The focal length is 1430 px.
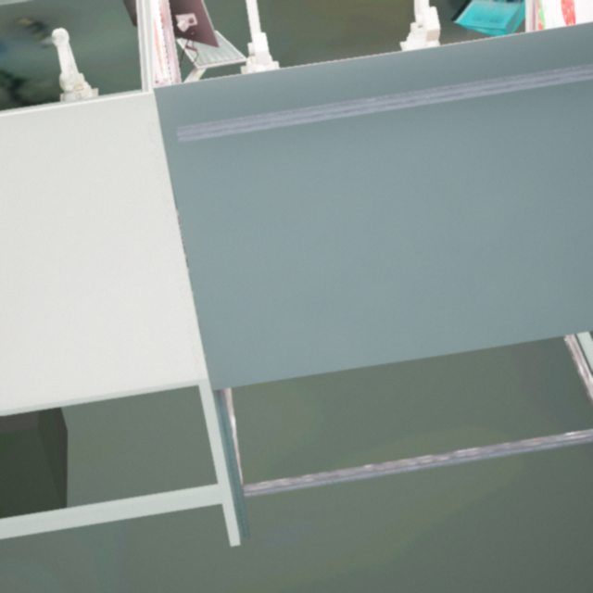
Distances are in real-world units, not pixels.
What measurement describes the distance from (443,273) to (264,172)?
0.63 m

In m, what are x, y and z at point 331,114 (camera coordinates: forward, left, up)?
(3.654, -0.089, 0.466)

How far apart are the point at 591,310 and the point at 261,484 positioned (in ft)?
3.86

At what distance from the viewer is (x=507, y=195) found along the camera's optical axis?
3.92m

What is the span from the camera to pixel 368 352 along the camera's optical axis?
423.0 cm

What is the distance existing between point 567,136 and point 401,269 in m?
0.59

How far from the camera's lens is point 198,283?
13.091 feet

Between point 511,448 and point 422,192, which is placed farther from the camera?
point 511,448

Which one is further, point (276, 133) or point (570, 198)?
point (570, 198)

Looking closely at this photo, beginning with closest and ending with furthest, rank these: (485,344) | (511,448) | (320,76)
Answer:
(320,76) < (485,344) < (511,448)

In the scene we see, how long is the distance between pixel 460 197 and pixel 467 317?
0.44 metres

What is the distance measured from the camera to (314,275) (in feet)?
13.18

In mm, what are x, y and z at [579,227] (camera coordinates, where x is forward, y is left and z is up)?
(4027, -798, 195)

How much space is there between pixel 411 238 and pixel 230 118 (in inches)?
25.54

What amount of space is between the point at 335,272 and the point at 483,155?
53.6 cm

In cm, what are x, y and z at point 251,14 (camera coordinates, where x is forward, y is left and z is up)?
(514.3, 16.2, 101.6)

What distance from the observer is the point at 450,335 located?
4.22 meters

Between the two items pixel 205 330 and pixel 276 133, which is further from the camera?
pixel 205 330

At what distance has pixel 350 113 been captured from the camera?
365.1 centimetres

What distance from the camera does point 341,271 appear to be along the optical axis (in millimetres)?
4021

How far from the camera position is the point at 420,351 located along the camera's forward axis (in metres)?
4.25

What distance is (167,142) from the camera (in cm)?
369.5

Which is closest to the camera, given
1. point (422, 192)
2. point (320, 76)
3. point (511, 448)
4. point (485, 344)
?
point (320, 76)
